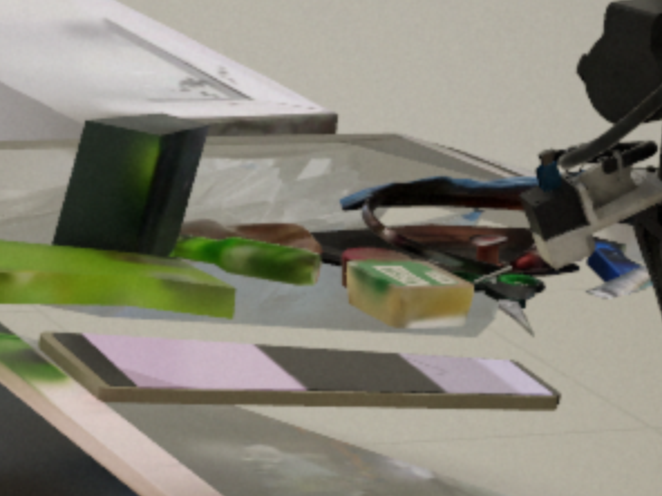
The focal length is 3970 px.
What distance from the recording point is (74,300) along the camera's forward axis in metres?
2.451

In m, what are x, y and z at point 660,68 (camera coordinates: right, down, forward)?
(0.194, -0.106, 2.343)

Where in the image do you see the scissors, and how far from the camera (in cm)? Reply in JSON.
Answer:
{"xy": [515, 284], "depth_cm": 257.6}

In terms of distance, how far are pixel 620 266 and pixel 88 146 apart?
1.214 feet

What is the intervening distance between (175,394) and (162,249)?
279mm

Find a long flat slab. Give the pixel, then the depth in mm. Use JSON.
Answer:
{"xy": [99, 365], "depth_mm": 2302}

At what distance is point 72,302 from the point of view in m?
2.451

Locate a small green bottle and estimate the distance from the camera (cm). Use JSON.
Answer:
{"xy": [289, 260], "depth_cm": 253.5}

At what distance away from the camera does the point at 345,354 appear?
7.786 feet

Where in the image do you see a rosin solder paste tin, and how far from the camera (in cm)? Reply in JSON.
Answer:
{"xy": [450, 298], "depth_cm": 247.9}

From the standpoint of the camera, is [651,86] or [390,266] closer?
[651,86]

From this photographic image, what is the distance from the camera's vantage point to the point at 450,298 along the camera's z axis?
2479mm

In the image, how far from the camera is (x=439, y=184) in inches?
104.00

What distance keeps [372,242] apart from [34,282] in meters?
0.302

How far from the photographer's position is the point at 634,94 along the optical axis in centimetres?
235.6

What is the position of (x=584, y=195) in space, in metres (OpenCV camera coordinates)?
(0.154, -0.032, 2.414)

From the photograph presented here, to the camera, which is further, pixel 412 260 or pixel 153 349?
pixel 412 260

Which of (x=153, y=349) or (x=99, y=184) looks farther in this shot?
(x=99, y=184)

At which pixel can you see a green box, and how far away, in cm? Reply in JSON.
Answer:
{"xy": [106, 275], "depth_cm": 245.3}

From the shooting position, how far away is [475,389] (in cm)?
232.8

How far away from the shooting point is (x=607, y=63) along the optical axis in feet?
7.762

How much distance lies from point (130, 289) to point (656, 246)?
32.8 cm

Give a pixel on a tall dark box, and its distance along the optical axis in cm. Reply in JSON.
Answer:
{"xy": [117, 182], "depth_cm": 249.9}
